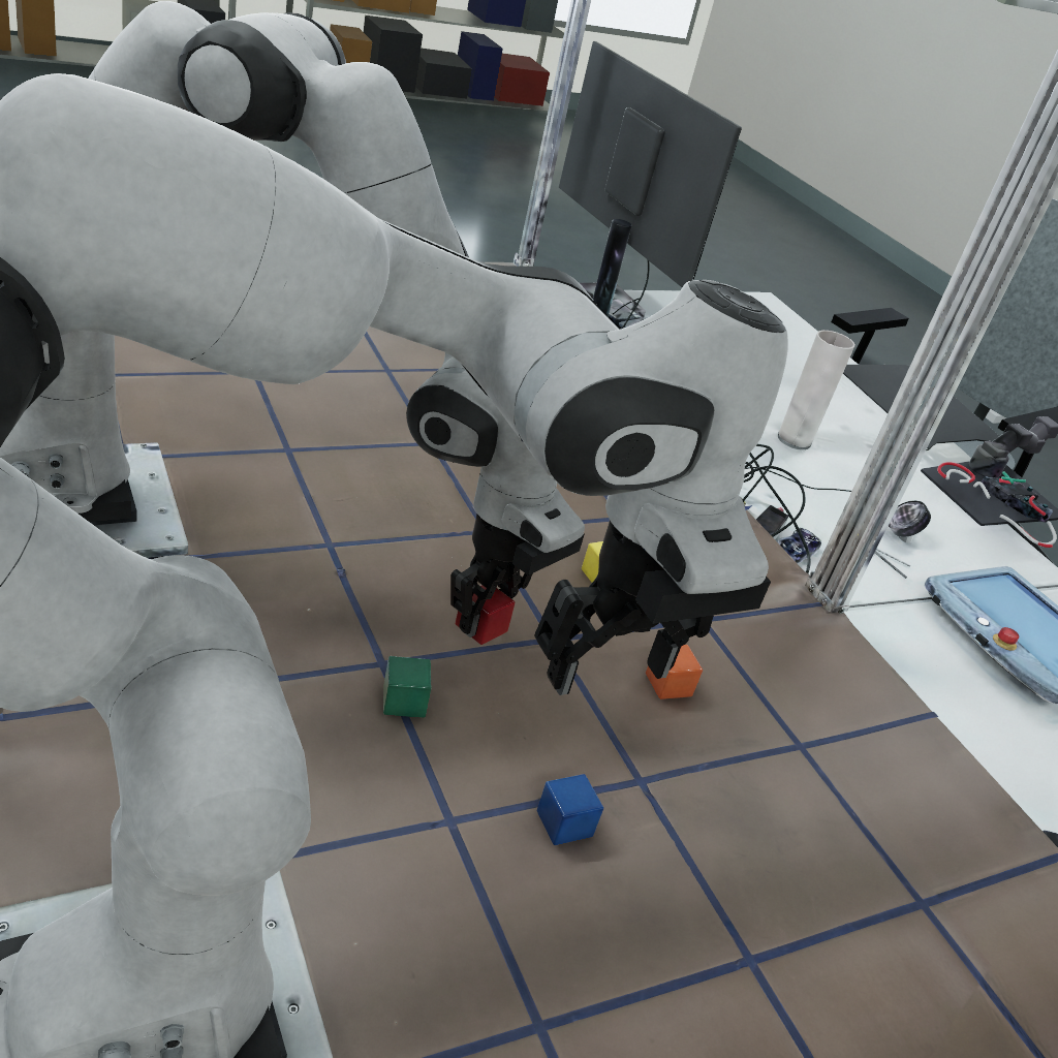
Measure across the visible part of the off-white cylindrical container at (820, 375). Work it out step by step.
True span ~ 24.5 cm
Opposite edges: (792, 448), (838, 332)
Apparent span = sqrt((838 - 792)**2 + (448 - 332)**2) = 125 px
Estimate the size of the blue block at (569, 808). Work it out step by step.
True span ~ 6.7 cm
Opposite edges: (562, 778), (576, 839)
Apparent span = sqrt((576 - 562)**2 + (839 - 778)**2) = 63 px
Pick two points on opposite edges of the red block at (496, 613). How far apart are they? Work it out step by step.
True span ~ 6.3 cm
Opposite edges: (487, 642), (503, 593)
Apparent span = sqrt((503 - 487)**2 + (642 - 593)**2) = 52 px
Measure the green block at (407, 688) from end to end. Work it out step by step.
True span ~ 6.8 cm
Opposite edges: (405, 715), (410, 657)
Apparent span = sqrt((410 - 405)**2 + (715 - 657)**2) = 58 px
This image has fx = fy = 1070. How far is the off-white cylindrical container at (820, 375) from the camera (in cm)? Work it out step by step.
Distance = focal length * true span / apparent span = 1070 * 24.5 / 125 = 209.7 cm
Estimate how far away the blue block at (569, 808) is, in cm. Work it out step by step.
Distance = focal length * true span / apparent span = 1070 * 6.7 / 63 = 113.8 cm
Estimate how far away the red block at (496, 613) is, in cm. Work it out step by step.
Distance = focal length * true span / apparent span = 1070 * 6.3 / 52 = 129.6 cm
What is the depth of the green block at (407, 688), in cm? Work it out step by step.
Distance = focal length * true span / apparent span = 1070 * 6.8 / 58 = 125.4 cm
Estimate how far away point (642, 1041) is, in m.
0.986
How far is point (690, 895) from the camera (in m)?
1.131
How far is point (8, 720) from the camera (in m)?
1.129
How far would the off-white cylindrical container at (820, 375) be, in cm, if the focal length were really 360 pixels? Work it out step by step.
Distance = focal length * true span / apparent span = 360 * 24.5 / 125 = 70.6 cm
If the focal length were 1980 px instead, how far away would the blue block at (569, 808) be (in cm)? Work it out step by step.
Distance = focal length * true span / apparent span = 1980 * 6.7 / 63 = 210.6 cm
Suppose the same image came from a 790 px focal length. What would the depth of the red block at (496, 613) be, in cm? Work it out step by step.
Distance = focal length * true span / apparent span = 790 * 6.3 / 52 = 95.7 cm
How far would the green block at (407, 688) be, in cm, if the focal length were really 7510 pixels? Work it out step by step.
Distance = focal length * true span / apparent span = 7510 * 6.8 / 58 = 880.5 cm
